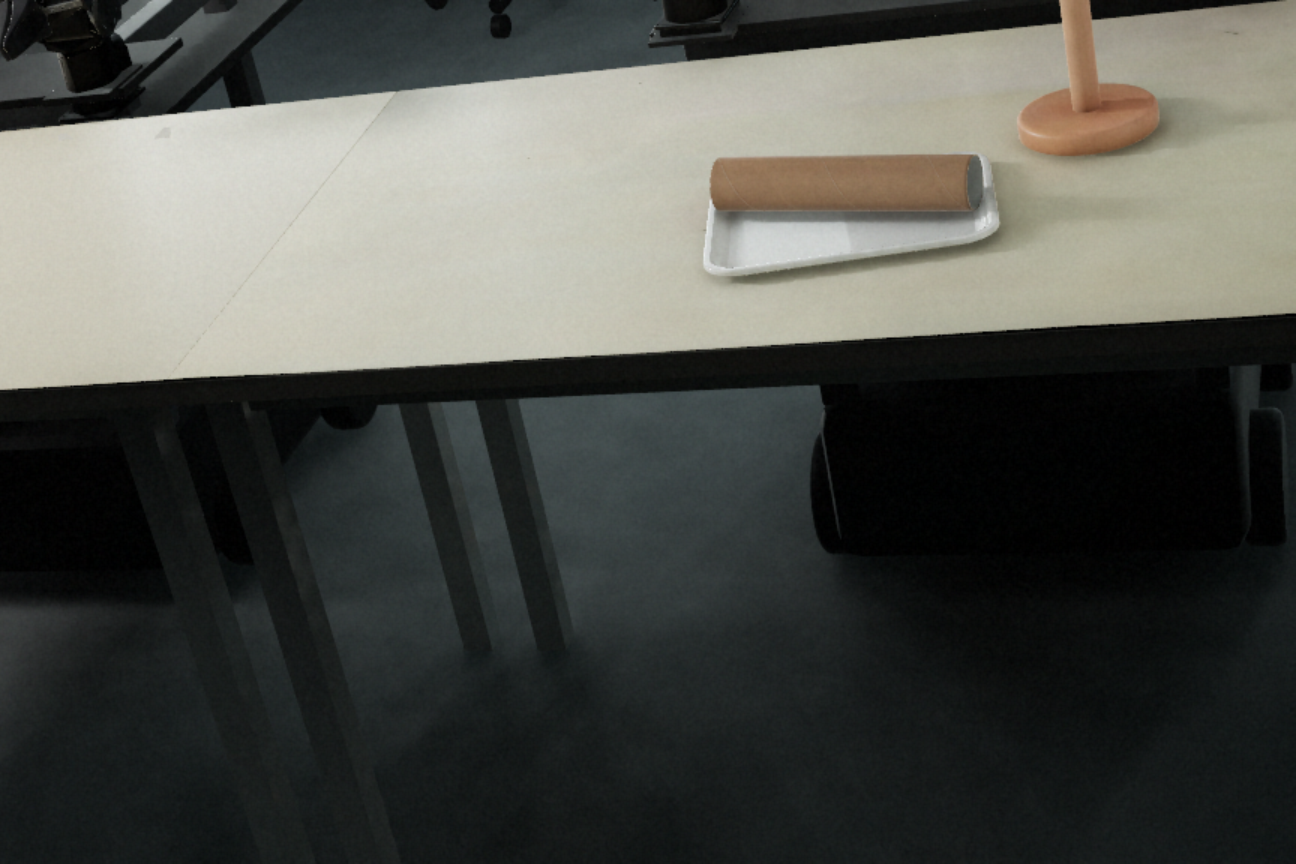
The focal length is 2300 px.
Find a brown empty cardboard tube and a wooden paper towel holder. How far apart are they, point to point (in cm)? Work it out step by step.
Brown empty cardboard tube: pixel (779, 189), depth ≈ 210.0 cm
Wooden paper towel holder: pixel (1125, 110), depth ≈ 213.1 cm
Difference in the image plane ≈ 33.4 cm
Depth difference = 213.1 - 210.0 = 3.1 cm
Total distance = sqrt(difference in the image plane^2 + depth difference^2) = sqrt(33.4^2 + 3.1^2) = 33.5 cm
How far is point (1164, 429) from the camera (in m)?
2.67
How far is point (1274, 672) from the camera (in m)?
2.60
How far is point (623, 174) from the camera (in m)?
2.31
